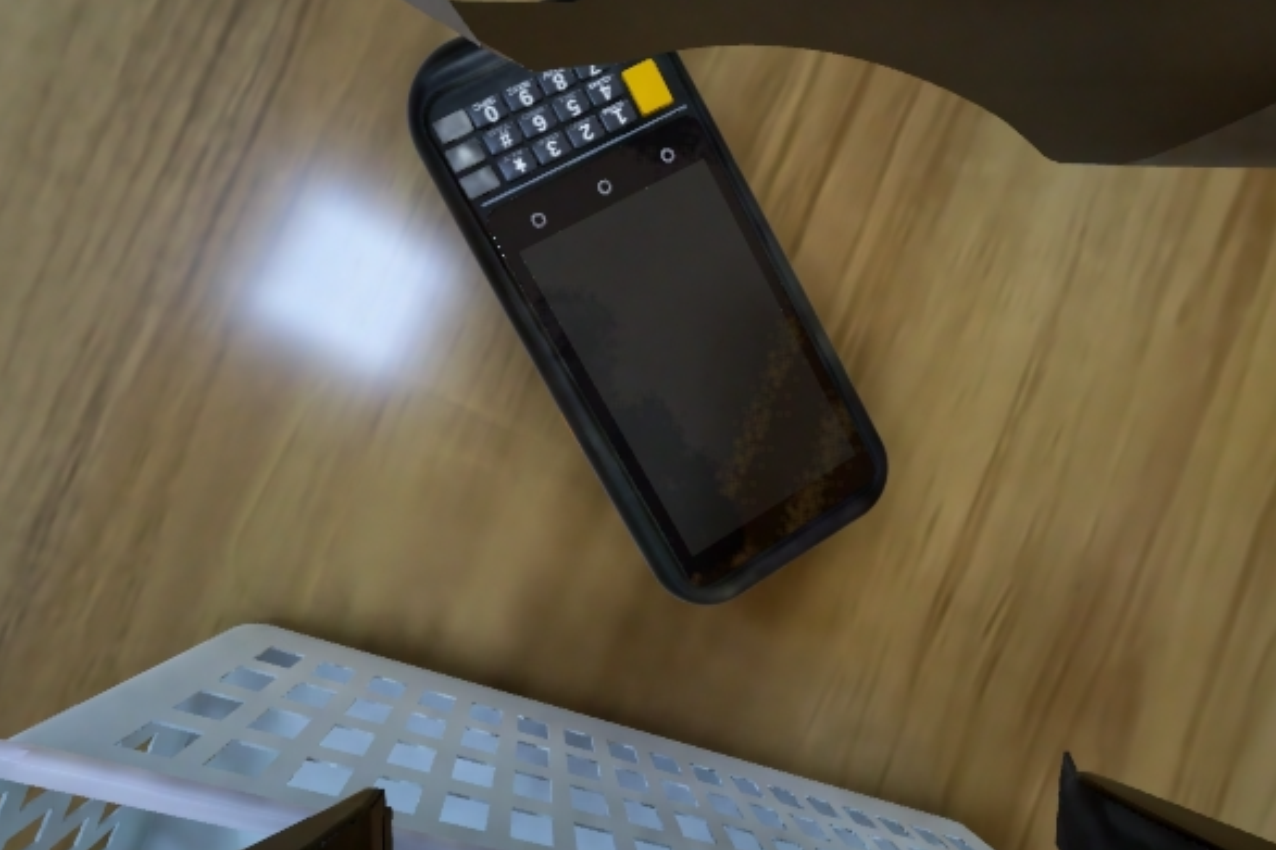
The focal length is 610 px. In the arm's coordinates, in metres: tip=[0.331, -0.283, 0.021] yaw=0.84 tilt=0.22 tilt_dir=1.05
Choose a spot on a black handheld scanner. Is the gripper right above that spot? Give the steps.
Black handheld scanner: at (664, 338)
Going straight down, the gripper lands at: (633, 582)
Gap right in the picture ≈ 0.004 m
Gap up in the picture ≈ 0.072 m
Picture right, in the arm's axes = (cos(yaw), sin(yaw)) = (cos(0.84), sin(0.84)) = (0.667, 0.745)
Picture up, in the arm's axes = (-sin(yaw), cos(yaw)) = (-0.745, 0.667)
Move = gap right * picture right + gap up * picture up = 0.004 * (0.667, 0.745) + 0.072 * (-0.745, 0.667) = (-0.051, 0.051) m
Target = tip + move = (0.331, -0.283) + (-0.051, 0.051) = (0.280, -0.232) m
Distance to move = sqrt((-0.051)^2 + 0.051^2) = 0.072 m
Lined up (within 0.02 m)? 0.072 >= 0.02, so no
